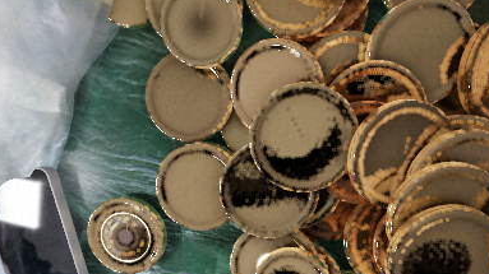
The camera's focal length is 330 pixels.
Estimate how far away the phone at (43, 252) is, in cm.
32.2
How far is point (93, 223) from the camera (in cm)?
30.5
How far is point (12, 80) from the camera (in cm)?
25.6
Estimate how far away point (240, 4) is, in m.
0.25
